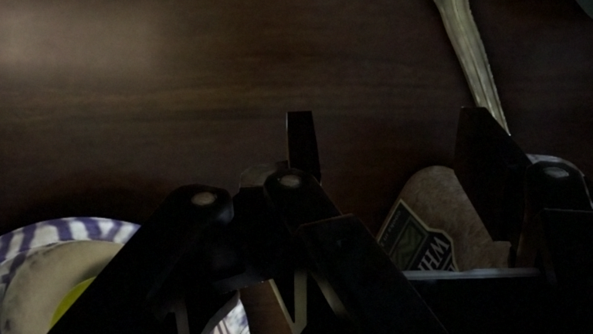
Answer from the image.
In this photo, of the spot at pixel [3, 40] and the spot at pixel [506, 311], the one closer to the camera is the spot at pixel [506, 311].
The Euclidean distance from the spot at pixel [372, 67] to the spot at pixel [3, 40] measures 0.174 m.
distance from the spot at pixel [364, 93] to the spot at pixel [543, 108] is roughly 0.101 m
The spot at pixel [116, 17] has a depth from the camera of 0.266 m.
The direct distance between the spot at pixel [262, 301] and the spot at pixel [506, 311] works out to 0.243 m.
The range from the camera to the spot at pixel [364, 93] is 0.295 m.
